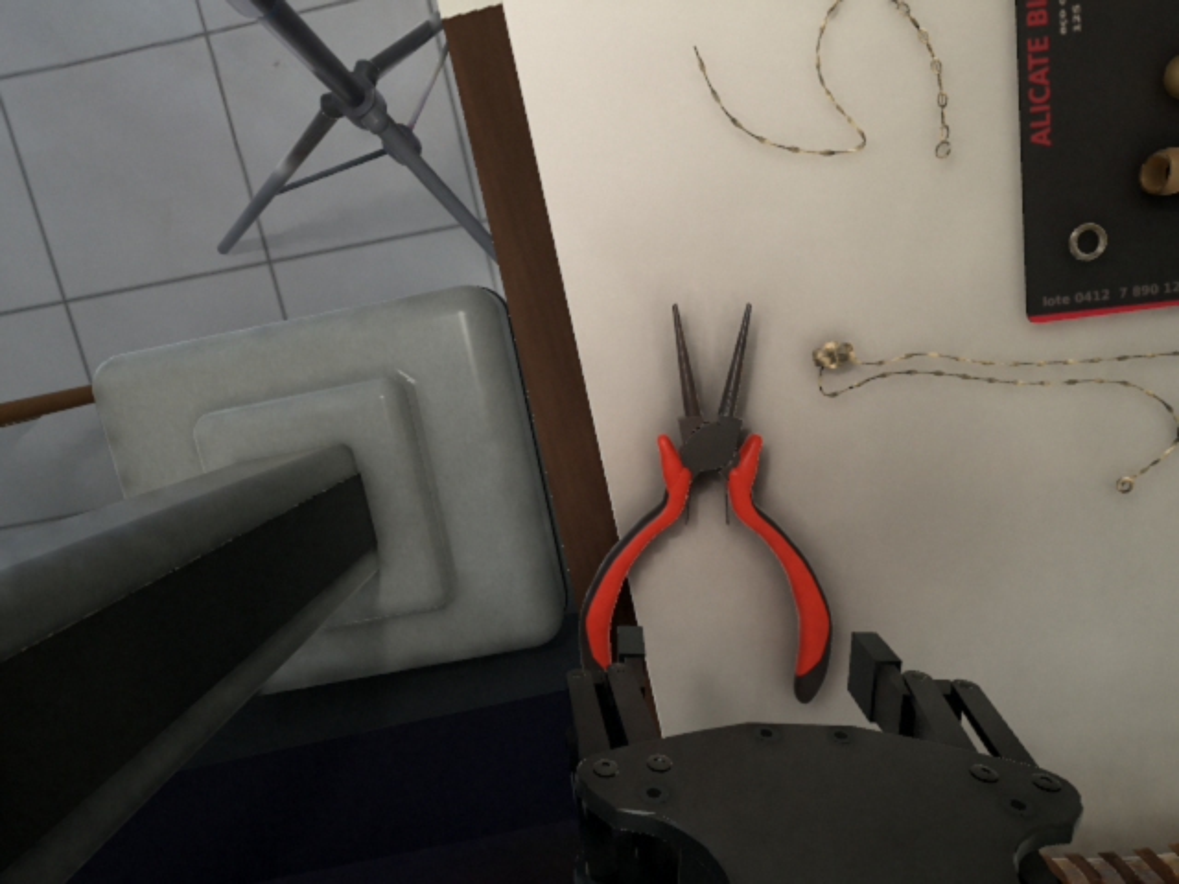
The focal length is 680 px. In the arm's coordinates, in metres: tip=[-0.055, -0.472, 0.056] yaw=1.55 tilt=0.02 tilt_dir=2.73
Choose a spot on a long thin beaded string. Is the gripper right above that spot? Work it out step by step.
Long thin beaded string: at (842, 352)
Where the gripper would land: (715, 591)
Error right in the picture ≈ 0.037 m
Error up in the picture ≈ 0.087 m
Picture right, in the arm's axes = (cos(yaw), sin(yaw)) = (cos(1.55), sin(1.55)) = (0.021, 1.000)
Picture up, in the arm's axes = (-sin(yaw), cos(yaw)) = (-1.000, 0.021)
Move = error right * picture right + error up * picture up = 0.037 * (0.021, 1.000) + 0.087 * (-1.000, 0.021) = (-0.086, 0.039) m
Goal = tip + move = (-0.055, -0.472) + (-0.086, 0.039) = (-0.141, -0.433) m
Length of the move = sqrt((-0.086)^2 + 0.039^2) = 0.094 m
Lined up (within 0.02 m)? 0.094 >= 0.02, so no
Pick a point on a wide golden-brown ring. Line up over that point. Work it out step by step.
Wide golden-brown ring: at (1159, 164)
Where the gripper would land: (715, 591)
Error right in the picture ≈ 0.133 m
Error up in the picture ≈ 0.148 m
Picture right, in the arm's axes = (cos(yaw), sin(yaw)) = (cos(1.55), sin(1.55)) = (0.021, 1.000)
Picture up, in the arm's axes = (-sin(yaw), cos(yaw)) = (-1.000, 0.021)
Move = error right * picture right + error up * picture up = 0.133 * (0.021, 1.000) + 0.148 * (-1.000, 0.021) = (-0.145, 0.136) m
Goal = tip + move = (-0.055, -0.472) + (-0.145, 0.136) = (-0.200, -0.336) m
Length of the move = sqrt((-0.145)^2 + 0.136^2) = 0.199 m
Already lined up (within 0.02 m)? 0.199 >= 0.02, so no
